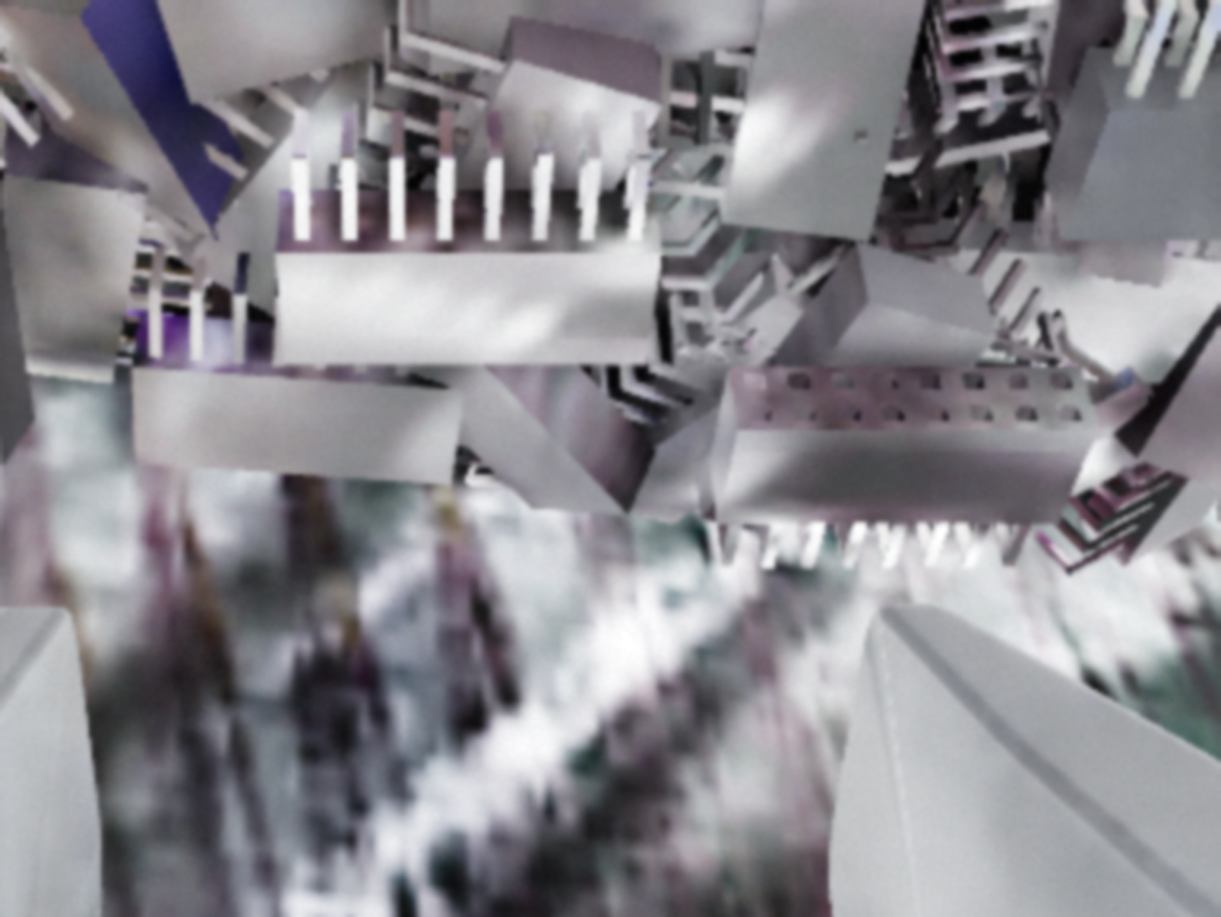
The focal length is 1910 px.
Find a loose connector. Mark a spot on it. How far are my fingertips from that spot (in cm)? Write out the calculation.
Where the fingertips would meet: pixel (468, 733), depth ≈ 7.8 cm
Loose connector: pixel (349, 267), depth ≈ 10.3 cm
Forward = object depth - fingertip depth = 10.3 - 7.8 = 2.5 cm
Right of the fingertips ≈ -0.6 cm
Down from the fingertips ≈ -2.3 cm
Straight-line distance = sqrt(forward^2 + right^2 + down^2) = sqrt(2.5^2 + (-0.6)^2 + (-2.3)^2) = 3.4 cm
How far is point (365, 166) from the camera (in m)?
0.12
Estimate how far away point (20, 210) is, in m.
0.12
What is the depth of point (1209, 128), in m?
0.10
